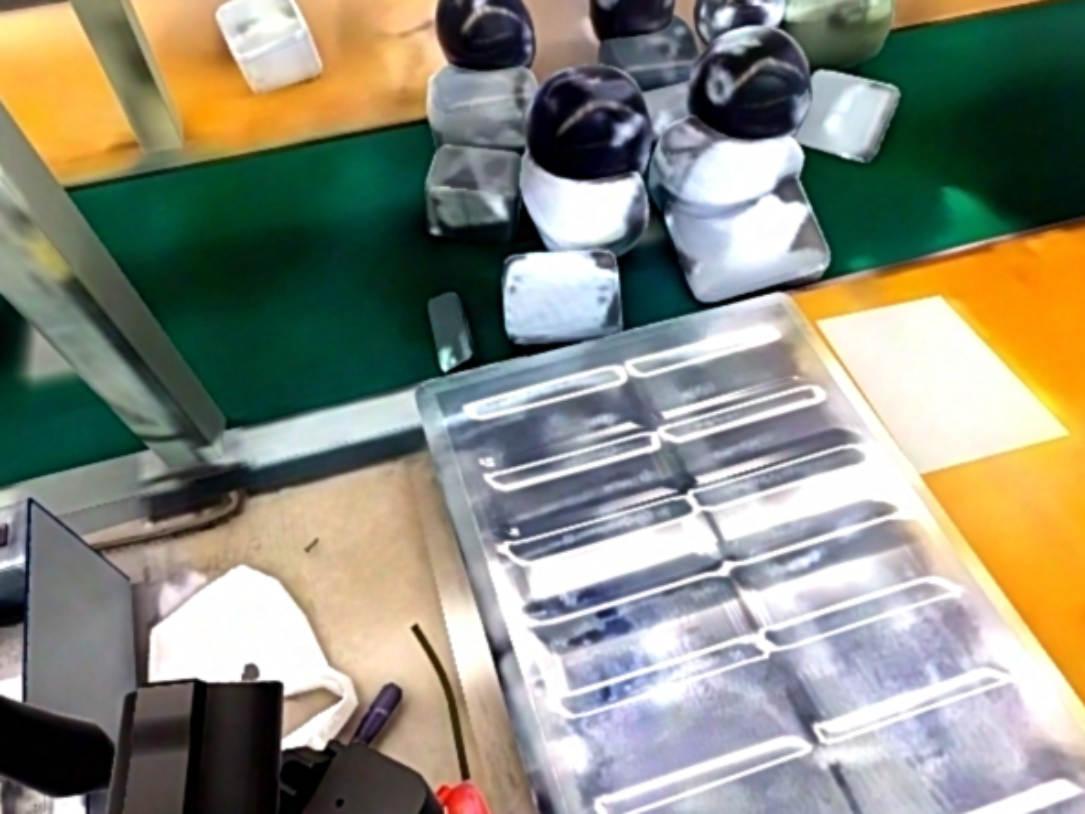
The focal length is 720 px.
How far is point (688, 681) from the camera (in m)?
0.459
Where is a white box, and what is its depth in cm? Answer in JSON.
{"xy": [269, 21], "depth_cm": 87.7}
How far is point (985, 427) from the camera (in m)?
0.628
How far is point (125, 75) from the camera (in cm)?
78.0
